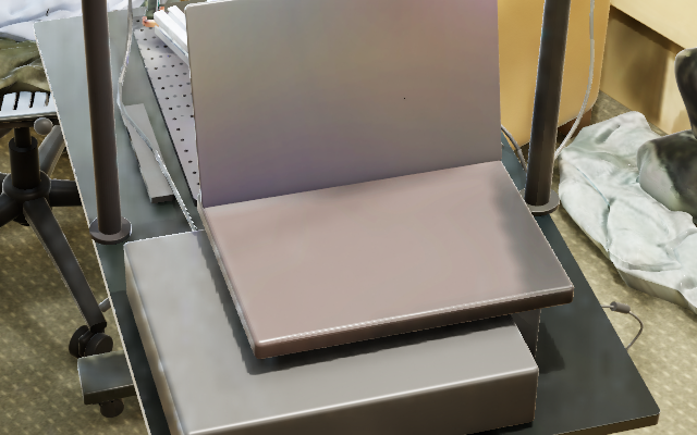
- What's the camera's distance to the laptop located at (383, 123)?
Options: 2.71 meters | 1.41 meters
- 2.71 meters
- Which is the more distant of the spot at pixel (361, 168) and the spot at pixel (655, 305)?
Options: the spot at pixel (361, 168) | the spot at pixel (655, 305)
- the spot at pixel (655, 305)
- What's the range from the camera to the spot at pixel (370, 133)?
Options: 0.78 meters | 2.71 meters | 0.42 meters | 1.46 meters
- 2.71 meters
